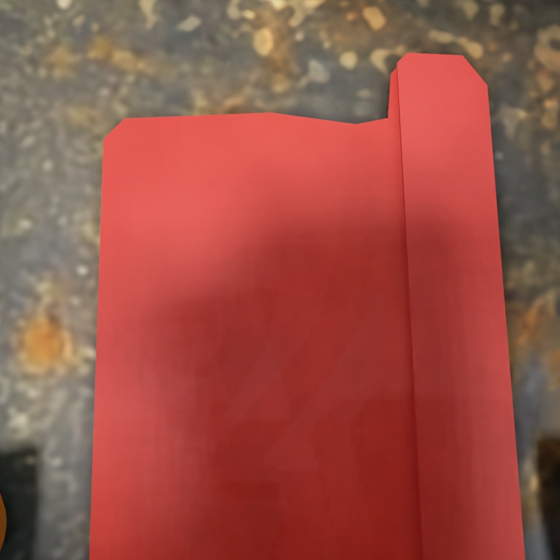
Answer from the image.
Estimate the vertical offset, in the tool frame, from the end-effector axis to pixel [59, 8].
6.4 cm up
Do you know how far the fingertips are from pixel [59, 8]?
10.3 cm
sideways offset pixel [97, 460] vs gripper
3.2 cm left
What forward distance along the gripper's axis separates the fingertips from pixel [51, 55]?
6.0 cm
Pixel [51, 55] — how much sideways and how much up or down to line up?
4.6 cm left / 5.5 cm up
